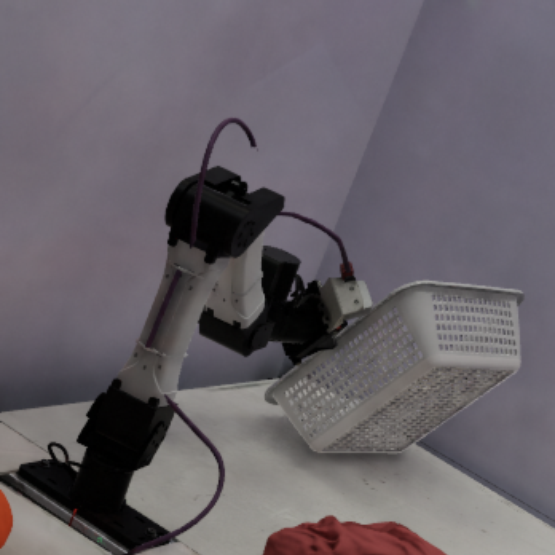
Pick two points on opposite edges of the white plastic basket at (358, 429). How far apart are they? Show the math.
Actual size ≈ 37.8 cm
Edges: (303, 437), (513, 290)
Size in pixels = sqrt((513 - 303)^2 + (437 - 290)^2) = 256 px
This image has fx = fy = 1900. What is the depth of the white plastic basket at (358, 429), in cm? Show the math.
Distance from the camera = focal length * actual size / size in pixels = 1900 * 37.8 / 256 = 280.5 cm
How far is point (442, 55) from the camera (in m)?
2.915
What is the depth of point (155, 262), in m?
2.661
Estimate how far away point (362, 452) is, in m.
2.817
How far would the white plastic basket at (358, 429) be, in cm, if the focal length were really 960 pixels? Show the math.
Distance from the camera = focal length * actual size / size in pixels = 960 * 37.8 / 256 = 141.8 cm
